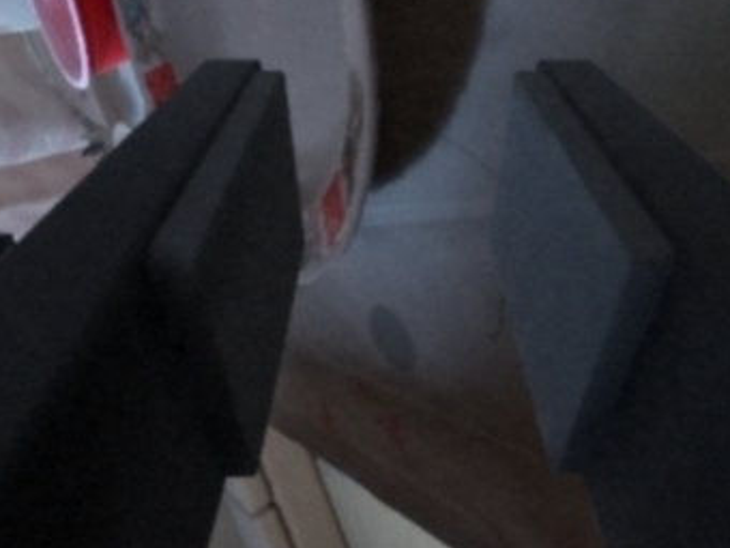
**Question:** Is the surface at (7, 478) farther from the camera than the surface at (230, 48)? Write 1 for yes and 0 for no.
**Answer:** 0

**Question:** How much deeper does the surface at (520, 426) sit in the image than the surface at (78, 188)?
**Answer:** 14.6 cm

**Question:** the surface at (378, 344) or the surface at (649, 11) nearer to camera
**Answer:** The surface at (649, 11)

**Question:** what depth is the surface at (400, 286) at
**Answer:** 21.0 cm

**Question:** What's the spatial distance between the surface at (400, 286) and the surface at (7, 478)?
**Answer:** 19.0 cm

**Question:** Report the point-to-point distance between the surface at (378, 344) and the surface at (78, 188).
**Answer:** 21.3 cm

